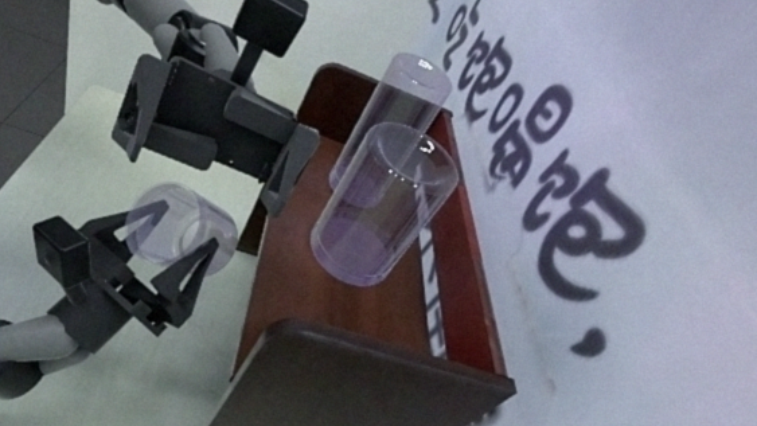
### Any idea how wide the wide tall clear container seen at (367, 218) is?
9.0 centimeters

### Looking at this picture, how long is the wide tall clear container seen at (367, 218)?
16.8 centimeters

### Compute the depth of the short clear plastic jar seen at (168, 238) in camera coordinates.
44.9 centimeters

